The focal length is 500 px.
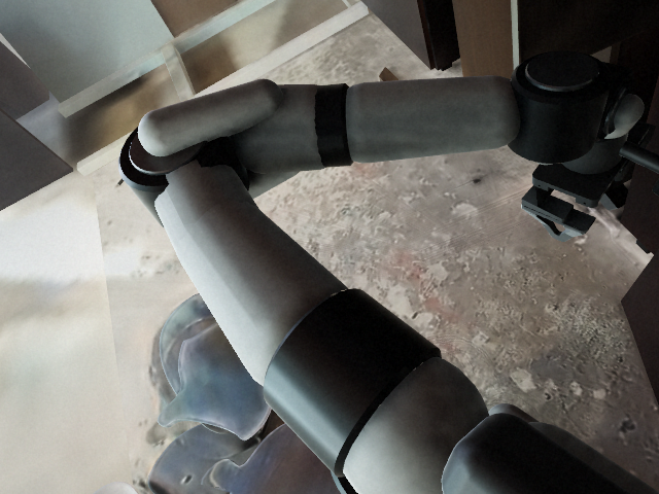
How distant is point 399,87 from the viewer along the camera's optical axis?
0.37m

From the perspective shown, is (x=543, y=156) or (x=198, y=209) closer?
(x=198, y=209)

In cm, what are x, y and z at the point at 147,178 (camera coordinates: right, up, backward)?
(-13.3, 5.0, -36.5)

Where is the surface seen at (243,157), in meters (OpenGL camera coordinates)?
(-0.068, 0.070, -0.396)

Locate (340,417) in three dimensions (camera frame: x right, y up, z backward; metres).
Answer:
(0.005, -0.082, -0.243)

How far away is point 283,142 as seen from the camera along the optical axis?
1.244 ft

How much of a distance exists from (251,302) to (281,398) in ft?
0.18

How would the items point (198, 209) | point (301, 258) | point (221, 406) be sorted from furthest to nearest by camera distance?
point (221, 406) > point (198, 209) > point (301, 258)

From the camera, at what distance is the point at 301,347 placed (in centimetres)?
26.1

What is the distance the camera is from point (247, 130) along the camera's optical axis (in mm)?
381

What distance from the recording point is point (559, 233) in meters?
0.56

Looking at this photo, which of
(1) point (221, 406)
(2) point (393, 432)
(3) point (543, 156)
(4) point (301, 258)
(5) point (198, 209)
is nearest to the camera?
(2) point (393, 432)

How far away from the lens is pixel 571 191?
480 mm

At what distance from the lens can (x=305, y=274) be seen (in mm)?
294

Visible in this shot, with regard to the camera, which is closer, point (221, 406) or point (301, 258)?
point (301, 258)

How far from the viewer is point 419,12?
1.51 meters

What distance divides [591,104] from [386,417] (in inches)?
9.67

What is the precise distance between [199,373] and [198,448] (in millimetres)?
188

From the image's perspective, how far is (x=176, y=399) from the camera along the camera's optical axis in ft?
4.25

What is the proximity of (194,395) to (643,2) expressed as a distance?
1208 mm

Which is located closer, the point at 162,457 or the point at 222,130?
the point at 222,130

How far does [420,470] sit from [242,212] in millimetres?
190

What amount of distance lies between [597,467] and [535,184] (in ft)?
0.95
